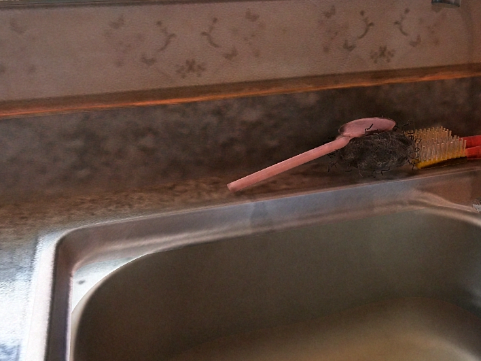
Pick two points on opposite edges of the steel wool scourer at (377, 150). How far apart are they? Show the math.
Actual span ≈ 9.6 cm
Opposite edges: (329, 157), (415, 145)
Span in pixels = √((415 − 329)² + (157 − 145)²) = 87 px
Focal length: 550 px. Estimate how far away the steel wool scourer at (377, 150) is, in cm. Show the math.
Depth = focal length × actual span / span in pixels = 550 × 9.6 / 87 = 60.7 cm
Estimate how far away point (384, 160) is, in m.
0.579
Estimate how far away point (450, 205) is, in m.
0.597
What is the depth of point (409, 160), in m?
0.615
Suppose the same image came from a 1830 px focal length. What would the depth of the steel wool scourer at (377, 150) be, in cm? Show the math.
Depth = focal length × actual span / span in pixels = 1830 × 9.6 / 87 = 201.9 cm
